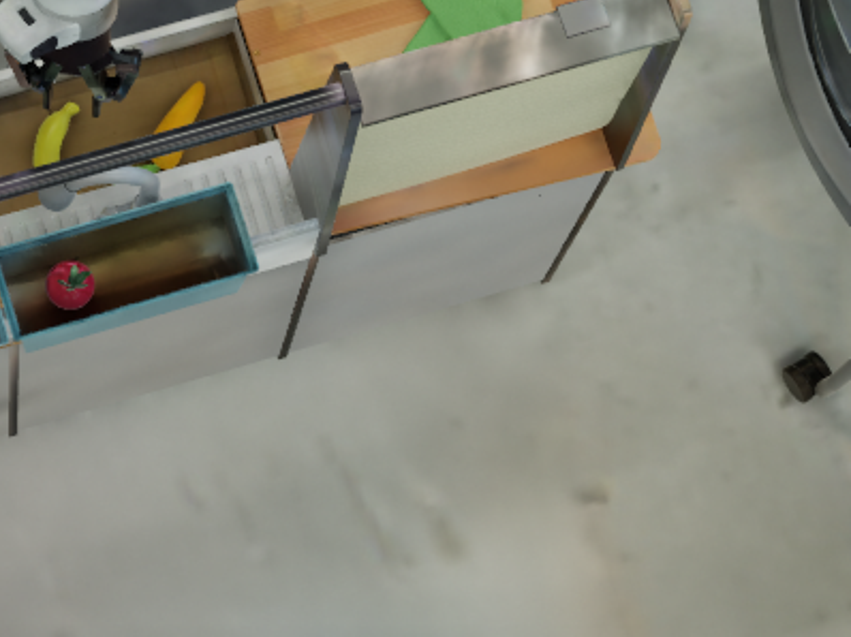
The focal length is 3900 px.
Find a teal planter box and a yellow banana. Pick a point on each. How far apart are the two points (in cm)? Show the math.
Teal planter box: pixel (204, 223), depth: about 405.9 cm
Yellow banana: pixel (48, 152), depth: about 424.1 cm
Difference across the image: about 18.3 cm
Depth difference = 424.1 - 405.9 = 18.2 cm
Total distance = sqrt(difference across the image^2 + depth difference^2) = sqrt(18.3^2 + 18.2^2) = 25.8 cm
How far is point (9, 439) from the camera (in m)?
4.68
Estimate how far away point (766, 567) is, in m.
4.67
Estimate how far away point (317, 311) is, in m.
4.50
